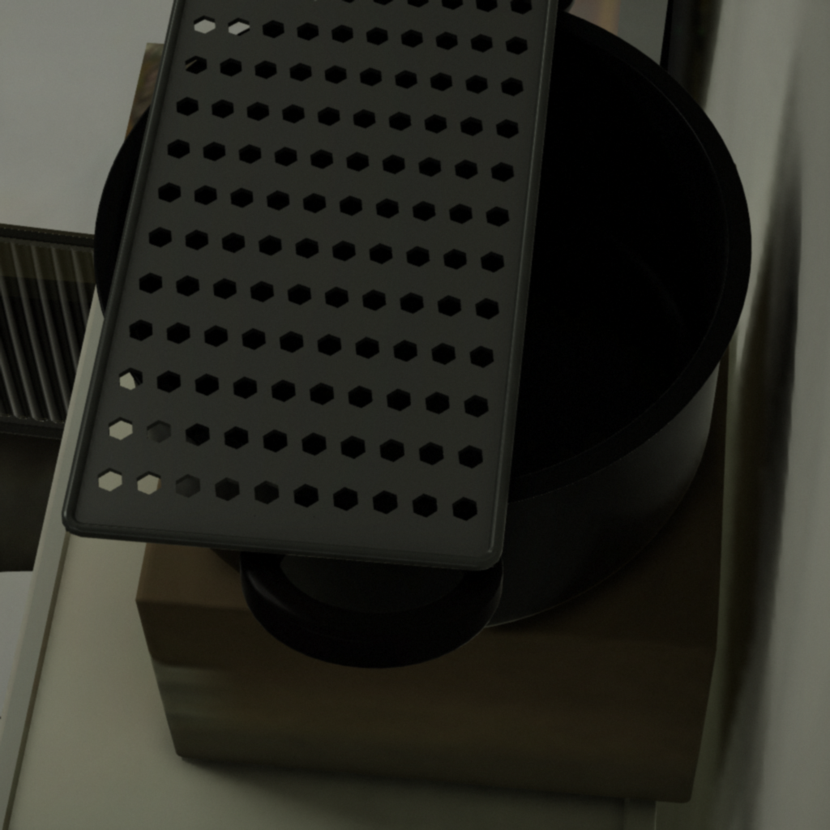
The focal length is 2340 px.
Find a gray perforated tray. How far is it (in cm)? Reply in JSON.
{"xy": [492, 111], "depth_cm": 93.1}
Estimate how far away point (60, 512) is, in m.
1.140
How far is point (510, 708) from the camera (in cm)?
99.1
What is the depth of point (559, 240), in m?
1.037
